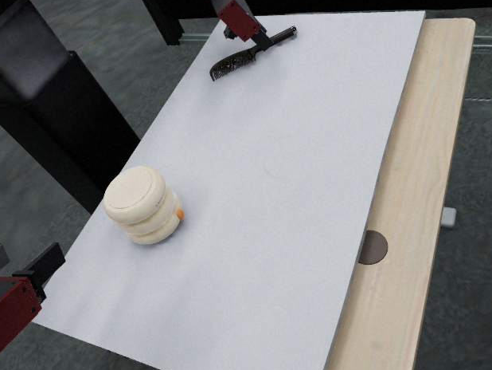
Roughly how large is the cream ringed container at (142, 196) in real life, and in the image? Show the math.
True size: about 12.8 cm
Opposite edges: (116, 176), (171, 232)
Size in the image = sqrt((171 - 116)^2 + (232 - 176)^2) = 78 px
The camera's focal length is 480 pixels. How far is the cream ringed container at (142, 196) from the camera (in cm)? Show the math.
Distance from the camera = focal length * true size / size in the image = 480 * 12.8 / 78 = 78.8 cm
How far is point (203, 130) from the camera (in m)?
0.951
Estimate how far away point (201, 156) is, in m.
0.903
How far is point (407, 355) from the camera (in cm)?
59.1
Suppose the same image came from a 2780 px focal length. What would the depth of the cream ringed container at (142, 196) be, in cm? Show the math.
Distance from the camera = focal length * true size / size in the image = 2780 * 12.8 / 78 = 456.2 cm
